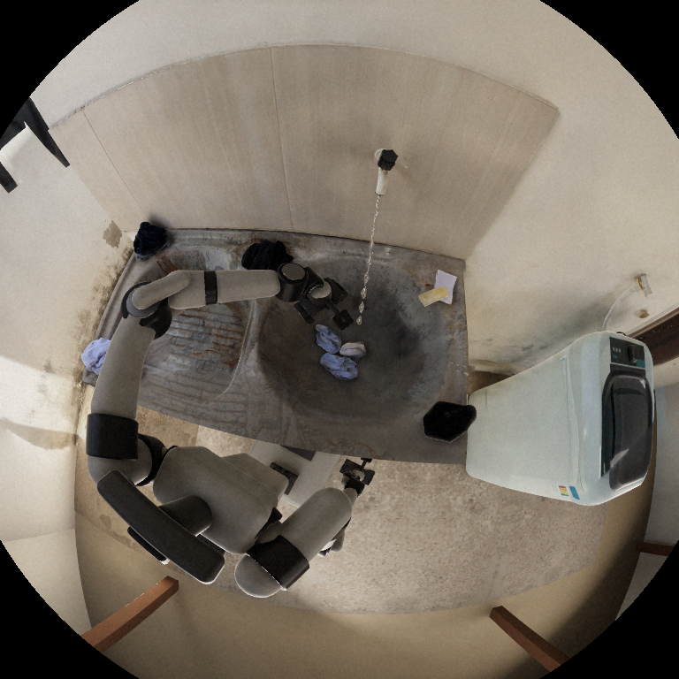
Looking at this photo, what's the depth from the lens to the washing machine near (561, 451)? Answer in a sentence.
The washing machine near (561, 451) sits about 70.8 cm away.
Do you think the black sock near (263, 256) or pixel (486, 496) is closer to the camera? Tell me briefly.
The black sock near (263, 256), it seems.
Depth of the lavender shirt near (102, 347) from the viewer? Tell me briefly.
60.4 cm from the camera.
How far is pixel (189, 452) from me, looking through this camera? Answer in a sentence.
That's 37.1 cm.
